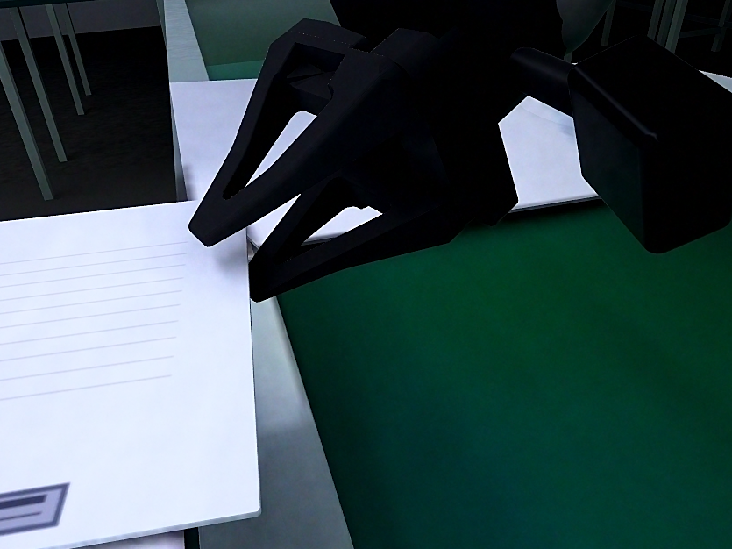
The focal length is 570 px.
camera to point (x=678, y=165) distance pls
Measure in centimetres. Round it. Answer in JSON. -> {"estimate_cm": 13}
What distance is point (x=295, y=22) from the camera at, in centimetres? Round it. Answer in JSON. -> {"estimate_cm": 127}
what is distance between point (x=678, y=165) and point (x=295, y=22)
Measure in centimetres. Round it. Answer in JSON. -> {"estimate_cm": 128}
How far is point (x=188, y=531) from point (x=659, y=452), in centimetres? Round it. Answer in JSON. -> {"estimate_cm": 22}
How long would a straight line from point (x=209, y=327) to point (x=456, y=53) be, in centimetres? Round it. Answer in JSON. -> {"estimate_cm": 11}
